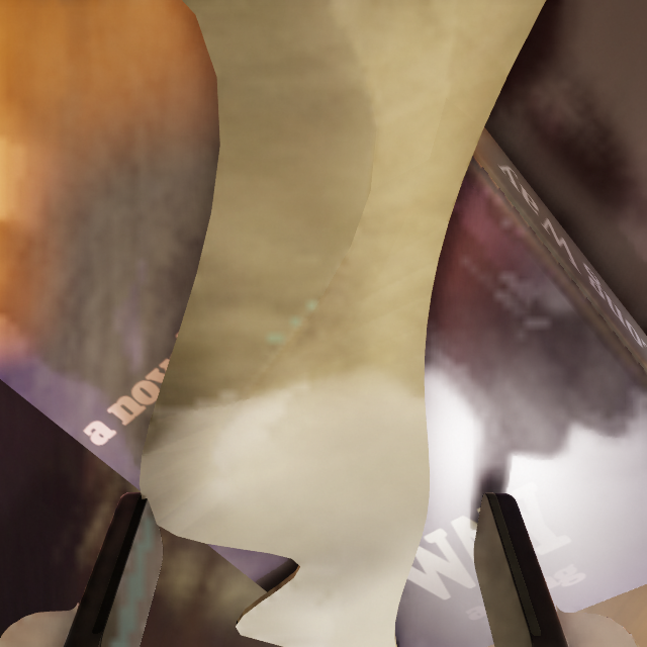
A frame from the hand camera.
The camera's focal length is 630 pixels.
Operator: Out of the spot at (557,47) and the spot at (111,417), which is closer to the end effector? Answer in a sentence.
Robot: Between the spot at (557,47) and the spot at (111,417), my fingertips are closest to the spot at (111,417).
Operator: Please report the distance between the lens and the spot at (26,10). Tell me briefly.
Robot: The spot at (26,10) is at a depth of 10.2 cm.
Operator: sideways move needed to align with the spot at (26,10)? Answer in a sentence.
Robot: The sideways correction needed to align the end effector with the spot at (26,10) is 4.6 cm to the left.
Operator: As viewed from the wrist camera, by how much is the spot at (26,10) above or below the gripper's line? Answer in a sentence.
Robot: In the end effector frame, the vertical misalignment between the approach axis and the spot at (26,10) is 10.1 cm up.
